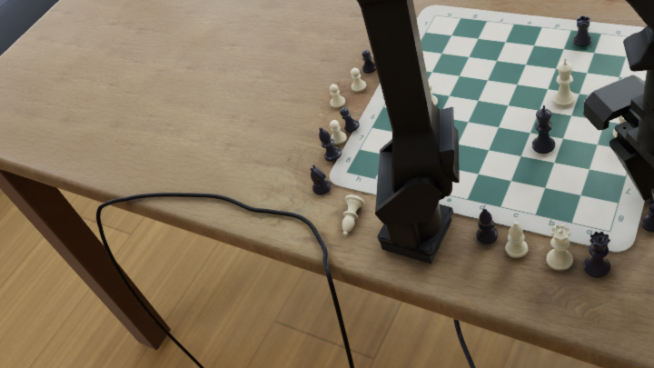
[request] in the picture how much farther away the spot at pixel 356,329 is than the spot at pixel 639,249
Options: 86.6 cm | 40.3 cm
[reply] 86.6 cm
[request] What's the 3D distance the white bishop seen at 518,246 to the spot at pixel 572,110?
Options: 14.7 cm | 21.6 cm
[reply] 21.6 cm
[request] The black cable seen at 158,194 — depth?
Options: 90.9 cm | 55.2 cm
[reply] 90.9 cm
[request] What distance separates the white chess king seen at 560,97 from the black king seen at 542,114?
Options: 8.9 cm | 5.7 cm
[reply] 8.9 cm
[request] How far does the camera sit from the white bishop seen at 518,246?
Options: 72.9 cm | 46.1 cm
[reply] 72.9 cm
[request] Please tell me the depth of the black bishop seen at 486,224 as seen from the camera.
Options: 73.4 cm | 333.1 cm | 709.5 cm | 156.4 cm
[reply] 73.4 cm
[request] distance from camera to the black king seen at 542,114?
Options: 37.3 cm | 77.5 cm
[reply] 77.5 cm
